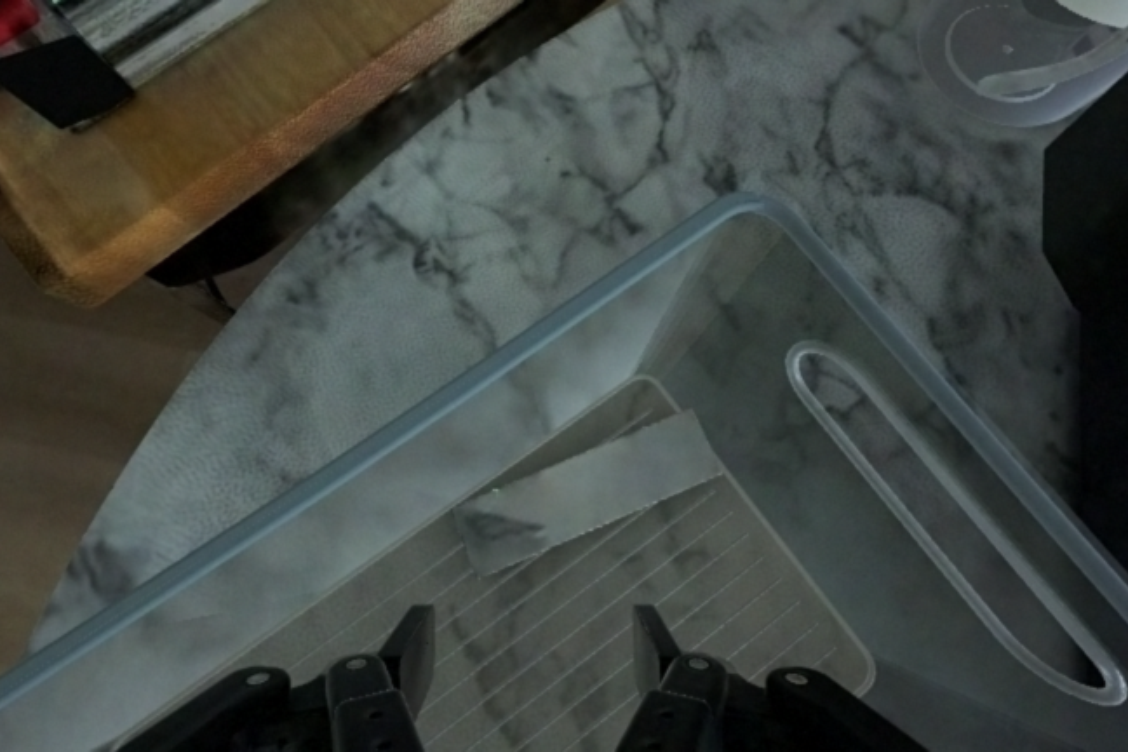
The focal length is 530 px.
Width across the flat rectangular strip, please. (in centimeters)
Roughly 2.7 centimetres.
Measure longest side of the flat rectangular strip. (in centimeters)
Roughly 9.6 centimetres at its longest.
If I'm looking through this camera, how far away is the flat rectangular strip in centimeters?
Roughly 18.9 centimetres from the viewpoint.
